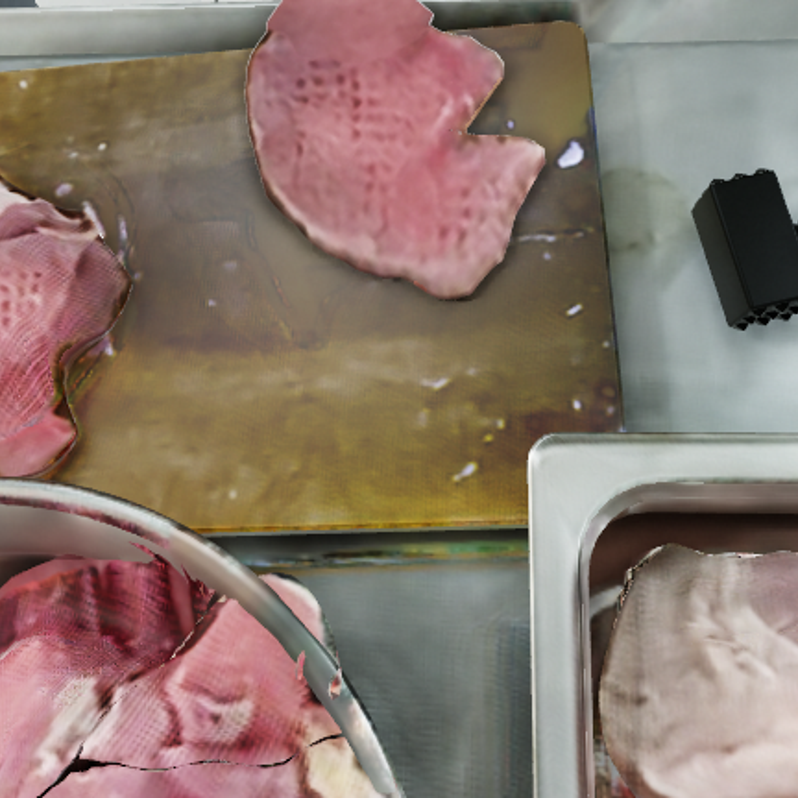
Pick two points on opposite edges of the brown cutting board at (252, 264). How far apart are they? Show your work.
Real size ≈ 24.2 cm
Endpoints: (233, 49), (277, 535)
Apparent size = √((277 − 233)² + (535 − 49)²) = 488 px
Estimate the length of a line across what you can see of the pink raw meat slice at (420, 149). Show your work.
Real size ≈ 14.9 cm
Endpoints: (245, 74), (526, 195)
Apparent size = √((526 − 245)² + (195 − 74)²) = 306 px
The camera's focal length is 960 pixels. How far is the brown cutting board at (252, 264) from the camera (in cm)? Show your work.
Depth = focal length × real size / apparent size = 960 × 24.2 / 488 = 47.6 cm
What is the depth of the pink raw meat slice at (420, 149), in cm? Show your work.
Depth = focal length × real size / apparent size = 960 × 14.9 / 306 = 46.7 cm
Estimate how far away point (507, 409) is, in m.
0.43
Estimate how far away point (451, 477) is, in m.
0.42
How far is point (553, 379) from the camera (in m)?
0.43
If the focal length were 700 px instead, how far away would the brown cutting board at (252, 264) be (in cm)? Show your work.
Depth = focal length × real size / apparent size = 700 × 24.2 / 488 = 34.7 cm
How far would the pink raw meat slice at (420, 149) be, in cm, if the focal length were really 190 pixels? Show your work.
Depth = focal length × real size / apparent size = 190 × 14.9 / 306 = 9.3 cm
